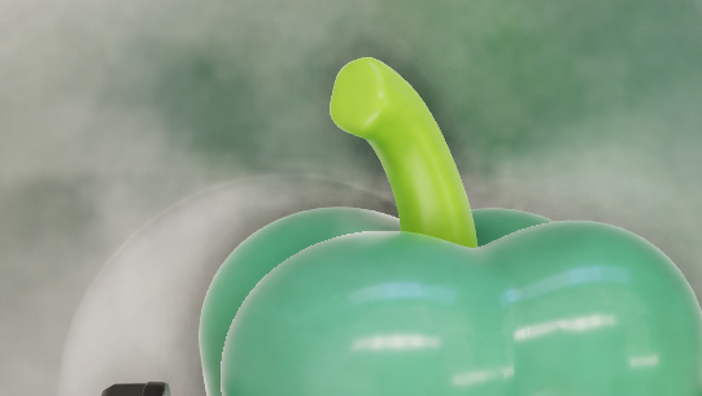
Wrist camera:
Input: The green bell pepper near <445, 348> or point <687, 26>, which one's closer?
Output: green bell pepper near <445, 348>
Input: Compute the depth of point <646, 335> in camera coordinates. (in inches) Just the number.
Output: 5.1
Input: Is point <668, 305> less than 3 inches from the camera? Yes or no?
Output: no
